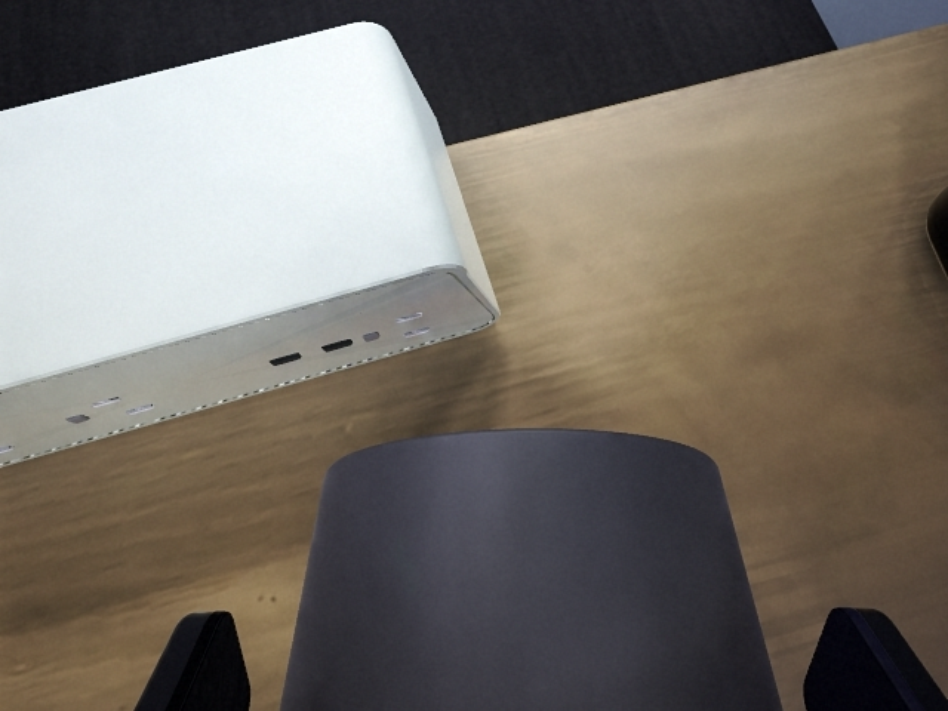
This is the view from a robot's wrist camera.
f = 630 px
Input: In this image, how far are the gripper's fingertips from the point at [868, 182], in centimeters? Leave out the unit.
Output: 19.1
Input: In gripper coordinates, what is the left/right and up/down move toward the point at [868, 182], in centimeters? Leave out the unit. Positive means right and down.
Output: (12.5, -3.6)
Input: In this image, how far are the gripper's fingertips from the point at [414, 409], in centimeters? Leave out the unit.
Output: 9.4
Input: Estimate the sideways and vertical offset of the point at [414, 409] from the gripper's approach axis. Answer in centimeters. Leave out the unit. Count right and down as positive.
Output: (-2.6, 2.2)
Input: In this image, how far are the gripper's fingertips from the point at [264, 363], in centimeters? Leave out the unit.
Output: 10.0
